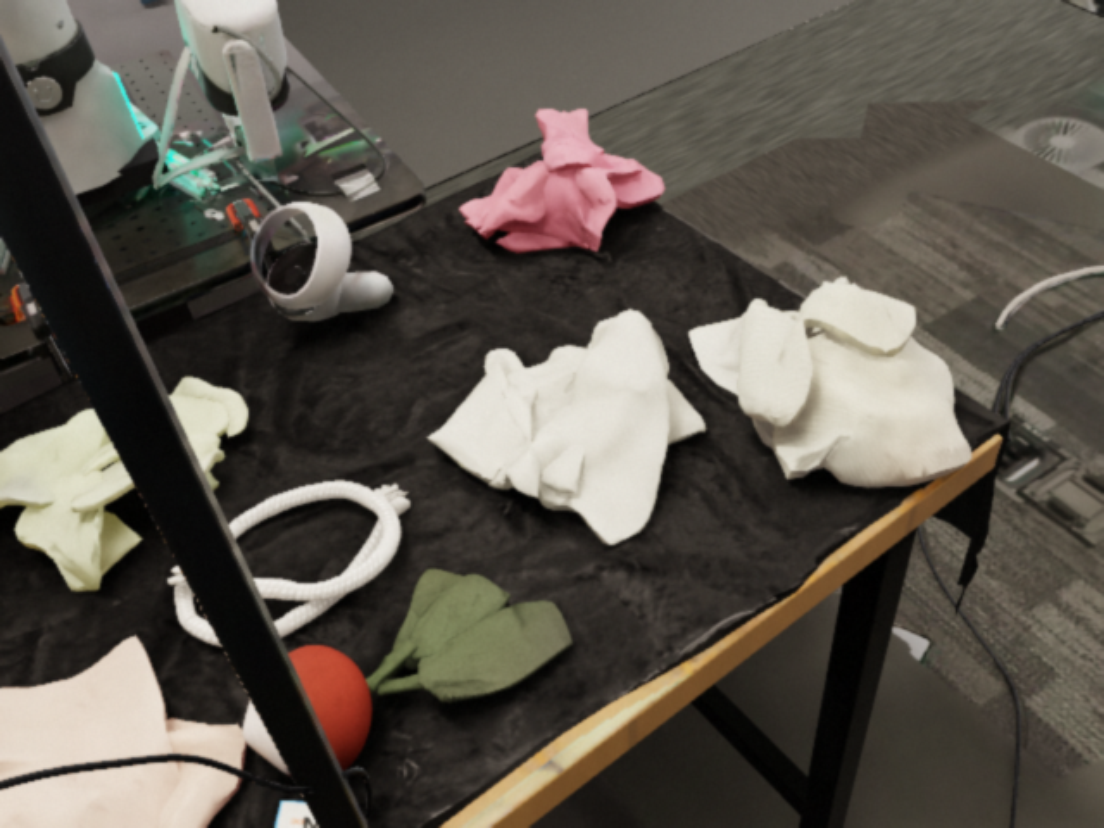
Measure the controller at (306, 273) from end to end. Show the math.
True span ≈ 9.0 cm
Edges: (271, 302), (349, 240)
Span in the image = √((349 - 271)² + (302 - 240)²) = 100 px
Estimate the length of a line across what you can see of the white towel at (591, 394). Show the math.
True span ≈ 17.7 cm
Edges: (528, 494), (643, 314)
Span in the image = √((643 - 528)² + (494 - 314)²) = 214 px
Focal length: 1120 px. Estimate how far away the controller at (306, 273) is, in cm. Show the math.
Distance from the camera = focal length × true span / span in the image = 1120 × 9.0 / 100 = 100.8 cm
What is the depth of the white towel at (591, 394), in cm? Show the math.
Distance from the camera = focal length × true span / span in the image = 1120 × 17.7 / 214 = 92.6 cm
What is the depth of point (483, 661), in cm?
76.4
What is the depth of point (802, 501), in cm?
87.0
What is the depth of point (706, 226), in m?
2.611
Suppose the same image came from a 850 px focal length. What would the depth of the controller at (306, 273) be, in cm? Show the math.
Distance from the camera = focal length × true span / span in the image = 850 × 9.0 / 100 = 76.5 cm
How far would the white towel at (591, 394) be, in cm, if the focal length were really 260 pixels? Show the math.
Distance from the camera = focal length × true span / span in the image = 260 × 17.7 / 214 = 21.5 cm
